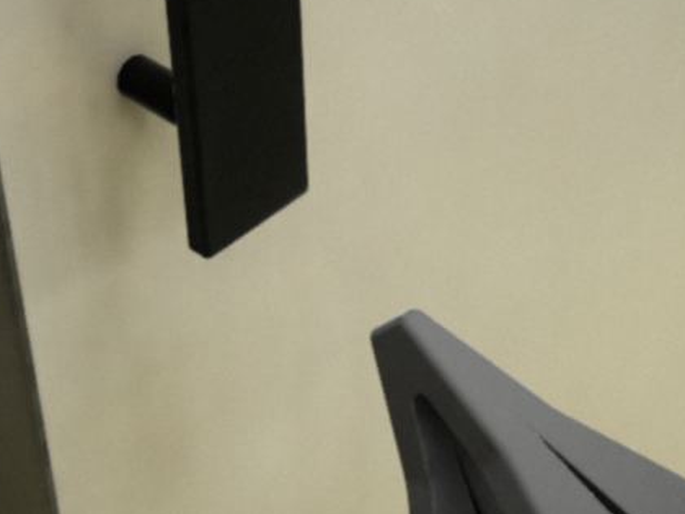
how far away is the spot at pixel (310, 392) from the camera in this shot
20.4 inches
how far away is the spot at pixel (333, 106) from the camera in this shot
18.4 inches
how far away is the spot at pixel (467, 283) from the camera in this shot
21.8 inches
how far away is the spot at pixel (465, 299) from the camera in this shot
22.0 inches
